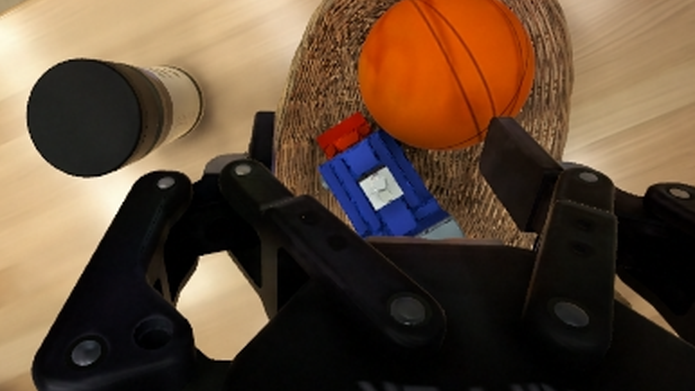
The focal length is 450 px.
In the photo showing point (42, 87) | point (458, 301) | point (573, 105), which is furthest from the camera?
point (573, 105)

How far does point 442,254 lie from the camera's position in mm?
97

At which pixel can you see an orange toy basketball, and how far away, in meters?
[413, 51], 0.212 meters

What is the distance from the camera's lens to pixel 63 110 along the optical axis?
16.1 centimetres

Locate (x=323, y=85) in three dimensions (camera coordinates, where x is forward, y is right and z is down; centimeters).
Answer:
(27.1, -1.7, -6.7)

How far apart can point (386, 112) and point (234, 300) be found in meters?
0.18

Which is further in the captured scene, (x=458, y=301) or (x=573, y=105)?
(x=573, y=105)

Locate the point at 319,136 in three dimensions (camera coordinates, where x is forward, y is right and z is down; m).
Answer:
(0.283, -0.020, -0.038)

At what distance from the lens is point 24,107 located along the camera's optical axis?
0.894ft

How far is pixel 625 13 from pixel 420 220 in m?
0.19

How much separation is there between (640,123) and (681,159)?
3.7 centimetres

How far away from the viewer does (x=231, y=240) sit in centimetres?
11.6

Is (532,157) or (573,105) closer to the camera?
(532,157)

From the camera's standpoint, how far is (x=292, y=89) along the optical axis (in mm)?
236

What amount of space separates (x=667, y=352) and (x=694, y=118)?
304 mm

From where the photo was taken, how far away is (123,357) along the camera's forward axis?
0.07 metres

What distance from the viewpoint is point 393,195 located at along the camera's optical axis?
23.1cm

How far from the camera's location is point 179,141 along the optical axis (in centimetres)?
29.0
